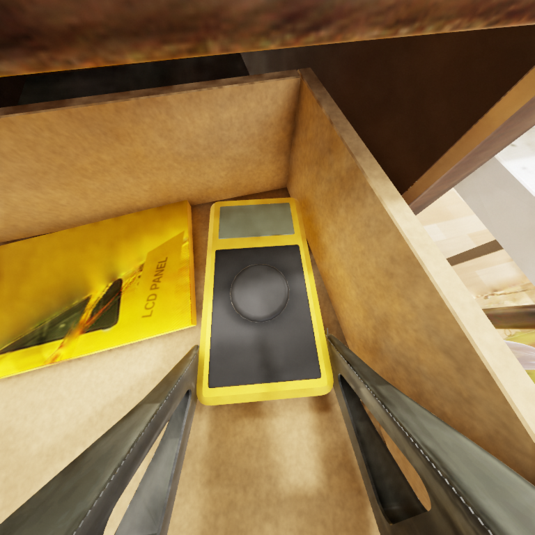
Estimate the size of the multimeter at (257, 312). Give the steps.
Actual span ≈ 12.2 cm
Edges: (247, 200), (266, 400)
Span in pixels = √((266 − 247)² + (400 − 200)²) = 201 px
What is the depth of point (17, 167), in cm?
10.0
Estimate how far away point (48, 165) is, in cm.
10.3
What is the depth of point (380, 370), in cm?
8.4
